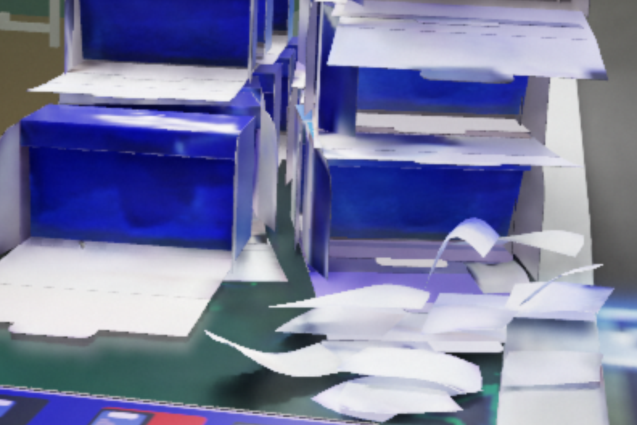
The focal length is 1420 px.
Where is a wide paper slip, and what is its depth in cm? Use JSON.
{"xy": [431, 371], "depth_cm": 61.1}
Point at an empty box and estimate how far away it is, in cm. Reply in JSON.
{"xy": [203, 12], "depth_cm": 100.4}
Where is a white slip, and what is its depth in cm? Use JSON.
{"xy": [390, 298], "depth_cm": 65.9}
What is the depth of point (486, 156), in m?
0.724
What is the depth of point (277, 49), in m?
1.145
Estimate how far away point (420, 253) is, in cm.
83.2
